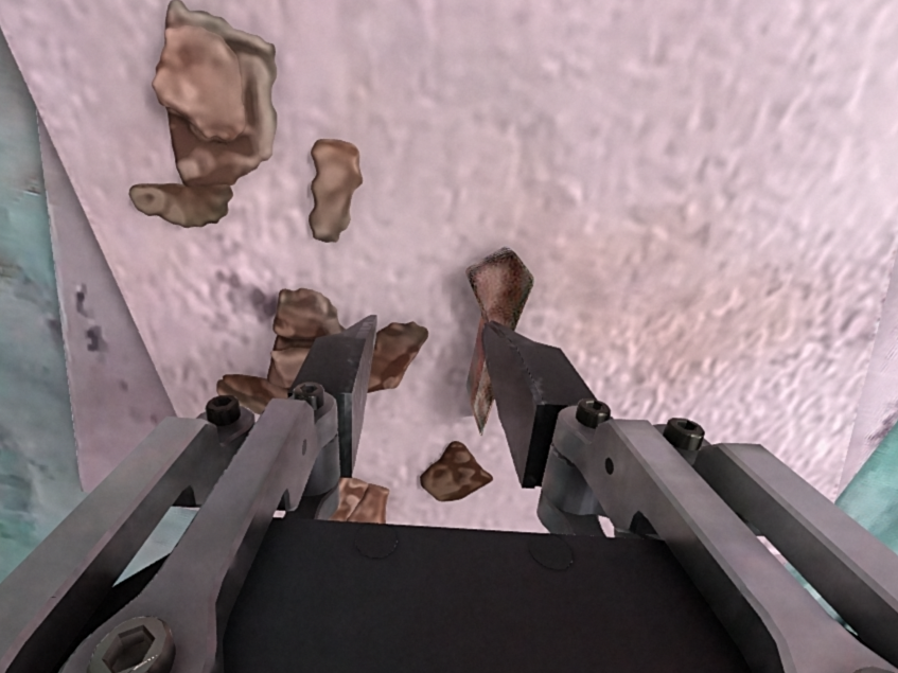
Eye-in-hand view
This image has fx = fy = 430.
Q: Along the gripper frame's vertical axis, how far is the lumpy brown fragment near (x=207, y=92) from where the gripper points? Reply in plain English.
A: To bring the jaws onto the lumpy brown fragment near (x=207, y=92) vertically in the wrist view, the gripper should travel 7 centimeters up.
Q: Is the lumpy brown fragment near (x=207, y=92) to the gripper's left or to its right? Reply in plain English.
A: The lumpy brown fragment near (x=207, y=92) lies to the gripper's left.
Q: left/right distance from the fingertips to point (x=89, y=320)
Reply in plain English.
A: The off-center distance of point (x=89, y=320) from the gripper centerline is 13 centimeters to the left.
Q: If the gripper were to line up with point (x=126, y=90), would it shift left or right? Reply in plain English.
A: The side of the gripper that point (x=126, y=90) is on is the left.
Q: What is the Euclidean distance from the gripper fingertips to point (x=404, y=335)? Reply in plain English.
A: The distance separating point (x=404, y=335) from the fingertips is 2 centimeters.
